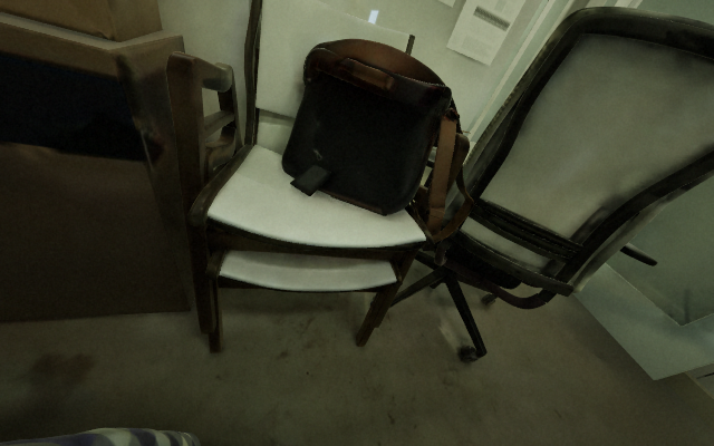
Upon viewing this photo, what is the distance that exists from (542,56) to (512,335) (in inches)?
46.78

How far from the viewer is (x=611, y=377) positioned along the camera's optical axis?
1124mm

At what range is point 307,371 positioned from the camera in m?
0.77

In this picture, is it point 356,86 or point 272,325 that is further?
point 272,325

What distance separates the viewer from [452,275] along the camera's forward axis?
1.05 m

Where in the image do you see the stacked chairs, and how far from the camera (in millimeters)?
[354, 274], 601 millimeters

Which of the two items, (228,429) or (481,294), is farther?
(481,294)

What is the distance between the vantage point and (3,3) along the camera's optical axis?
0.33 metres

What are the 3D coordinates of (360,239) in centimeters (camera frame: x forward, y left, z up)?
(46.7, -0.8, -3.3)

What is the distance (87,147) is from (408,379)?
42.48 inches

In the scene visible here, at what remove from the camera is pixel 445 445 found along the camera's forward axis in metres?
0.73

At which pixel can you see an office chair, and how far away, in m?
(588,117), 0.513 m

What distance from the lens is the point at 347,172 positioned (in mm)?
574

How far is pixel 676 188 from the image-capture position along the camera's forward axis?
499mm

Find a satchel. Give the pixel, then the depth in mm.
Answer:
(383, 127), 551 mm

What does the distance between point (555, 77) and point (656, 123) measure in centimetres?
21.6

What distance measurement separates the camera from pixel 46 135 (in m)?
0.40

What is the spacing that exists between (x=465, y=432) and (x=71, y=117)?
4.215 ft

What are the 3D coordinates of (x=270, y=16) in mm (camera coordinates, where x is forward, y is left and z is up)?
(594, 225, 538)

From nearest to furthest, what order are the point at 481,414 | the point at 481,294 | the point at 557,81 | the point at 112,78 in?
the point at 112,78, the point at 557,81, the point at 481,414, the point at 481,294
